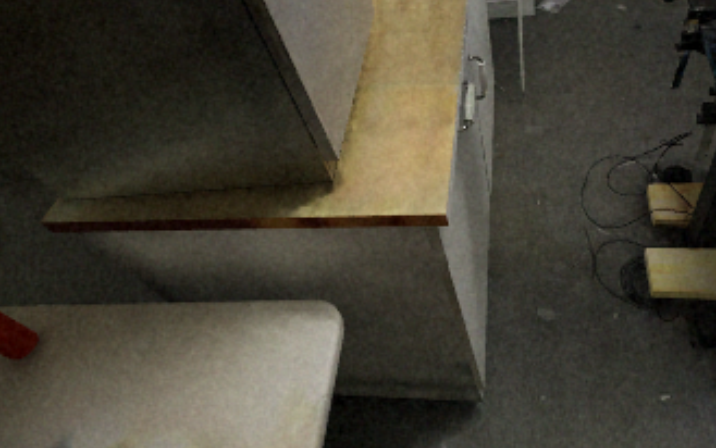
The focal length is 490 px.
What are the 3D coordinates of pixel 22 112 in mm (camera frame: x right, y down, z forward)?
(-426, -152, 716)

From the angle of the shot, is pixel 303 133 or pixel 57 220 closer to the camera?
pixel 303 133

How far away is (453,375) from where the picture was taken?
122.0cm

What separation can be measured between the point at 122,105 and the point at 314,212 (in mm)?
275

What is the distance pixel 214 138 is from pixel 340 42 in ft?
0.734

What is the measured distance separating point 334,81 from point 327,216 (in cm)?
18.9

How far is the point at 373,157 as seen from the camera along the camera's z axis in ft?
2.448

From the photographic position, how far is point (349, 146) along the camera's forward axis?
77.5cm

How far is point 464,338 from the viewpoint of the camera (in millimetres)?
1018

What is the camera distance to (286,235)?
798mm

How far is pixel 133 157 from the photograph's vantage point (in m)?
0.763

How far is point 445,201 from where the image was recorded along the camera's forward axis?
0.660 meters

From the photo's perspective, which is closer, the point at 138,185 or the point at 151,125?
the point at 151,125

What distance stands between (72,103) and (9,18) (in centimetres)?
12.3

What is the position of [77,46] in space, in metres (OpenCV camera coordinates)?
(-0.311, -0.205, 0.604)

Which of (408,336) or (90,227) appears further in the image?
(408,336)

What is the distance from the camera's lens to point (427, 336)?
41.01 inches

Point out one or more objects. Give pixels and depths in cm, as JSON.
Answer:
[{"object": "red tumbler", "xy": [16, 344], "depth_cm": 93.9}]
